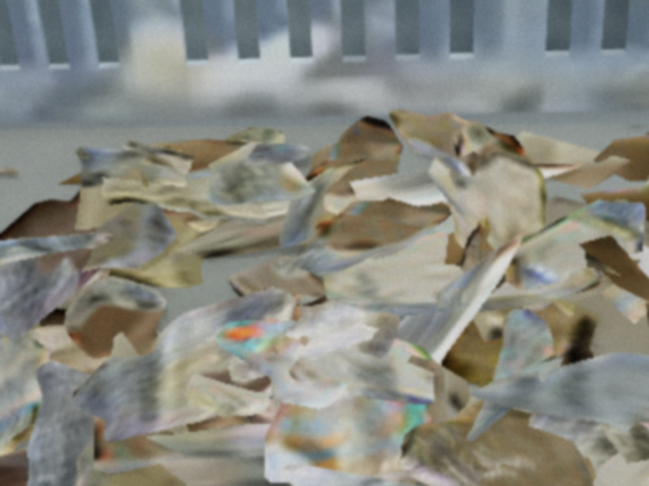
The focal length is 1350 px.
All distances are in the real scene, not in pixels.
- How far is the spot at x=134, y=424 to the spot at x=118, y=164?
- distance from the spot at x=134, y=424 to the spot at x=118, y=164 is roughly 7.5 cm
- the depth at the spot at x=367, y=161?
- Measured from the camera, the spot at x=367, y=161 is 29.3 cm away.
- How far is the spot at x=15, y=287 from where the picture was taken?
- The distance between the lens and the spot at x=15, y=287 is 26.7 cm.
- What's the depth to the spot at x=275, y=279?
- Looking through the camera, the spot at x=275, y=279 is about 26.6 cm away.
